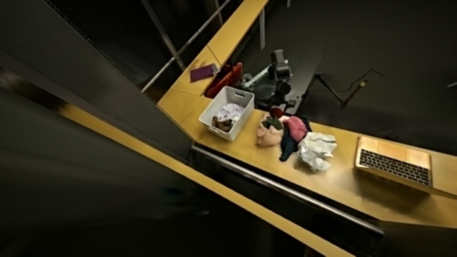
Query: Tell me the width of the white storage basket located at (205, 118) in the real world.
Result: 32.0 cm.
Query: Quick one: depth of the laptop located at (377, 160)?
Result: 75.0 cm.
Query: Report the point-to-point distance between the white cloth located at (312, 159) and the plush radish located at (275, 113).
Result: 33.5 cm.
